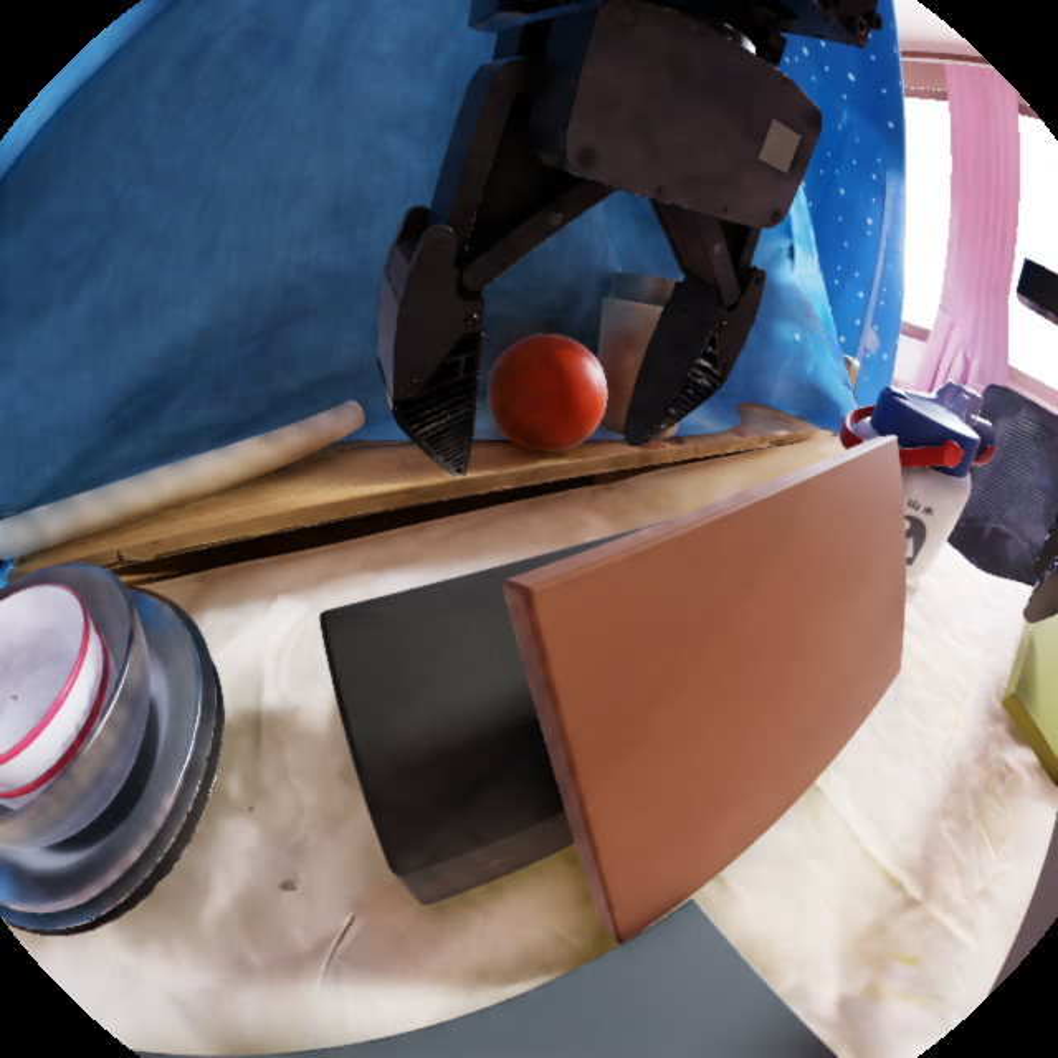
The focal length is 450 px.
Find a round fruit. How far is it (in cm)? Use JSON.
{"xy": [543, 382], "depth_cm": 22.8}
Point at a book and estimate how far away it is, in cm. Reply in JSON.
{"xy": [772, 660], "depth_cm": 11.5}
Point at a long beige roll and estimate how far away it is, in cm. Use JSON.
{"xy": [81, 516], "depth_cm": 14.3}
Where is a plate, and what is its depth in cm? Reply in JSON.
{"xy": [147, 862], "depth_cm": 7.0}
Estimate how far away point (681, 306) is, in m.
0.157
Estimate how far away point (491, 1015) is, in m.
0.072
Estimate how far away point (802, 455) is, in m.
0.344
